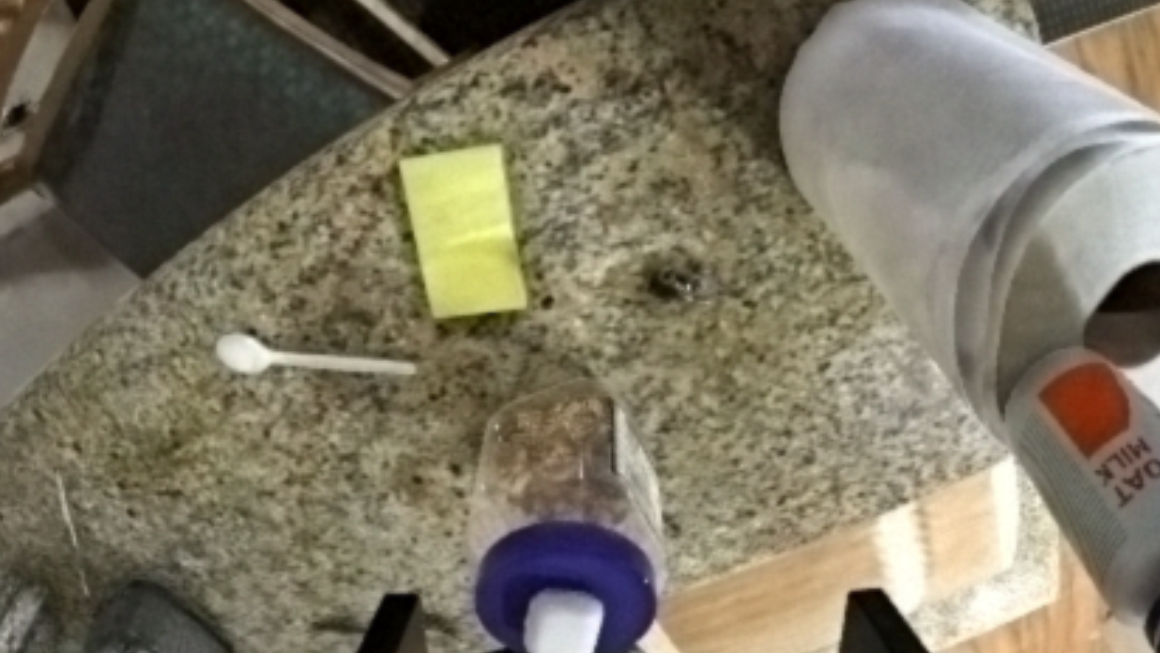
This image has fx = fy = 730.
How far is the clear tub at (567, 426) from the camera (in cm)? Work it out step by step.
Physical size ~ 12.7 cm
Opposite edges: (478, 469), (658, 491)
Size in the image = sqrt((658 - 478)**2 + (491 - 469)**2) = 181 px
Distance from the camera = focal length * physical size / size in the image = 730 * 12.7 / 181 = 51.2 cm
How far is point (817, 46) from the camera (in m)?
0.383
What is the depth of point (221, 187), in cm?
79.4
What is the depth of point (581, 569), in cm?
41.0
